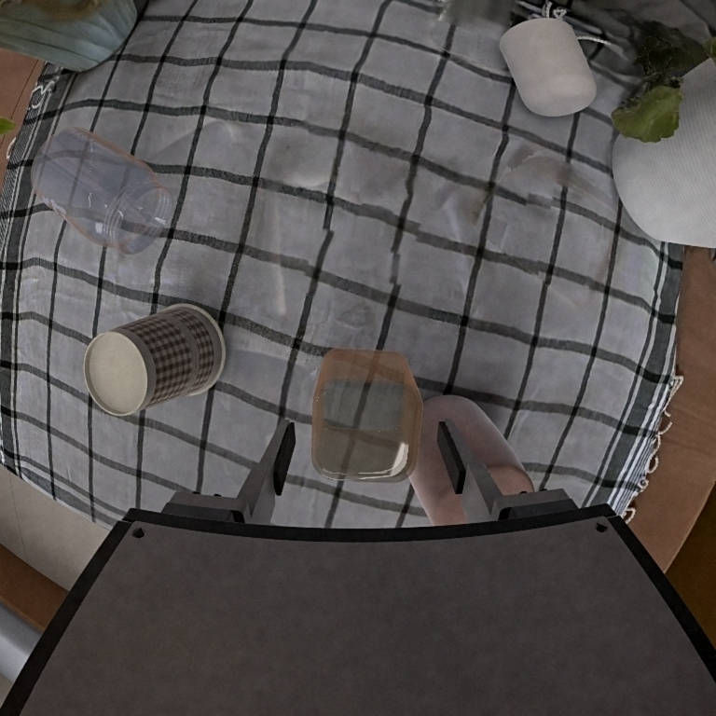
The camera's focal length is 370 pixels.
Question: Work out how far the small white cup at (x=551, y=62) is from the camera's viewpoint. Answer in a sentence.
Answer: The small white cup at (x=551, y=62) sits about 178 mm away.

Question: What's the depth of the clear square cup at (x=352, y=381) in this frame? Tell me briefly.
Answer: 183 mm from the camera.

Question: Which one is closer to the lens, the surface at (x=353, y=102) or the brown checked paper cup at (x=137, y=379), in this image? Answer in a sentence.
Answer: That would be the brown checked paper cup at (x=137, y=379).

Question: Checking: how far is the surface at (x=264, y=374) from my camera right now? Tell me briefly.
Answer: Close to 275 mm.

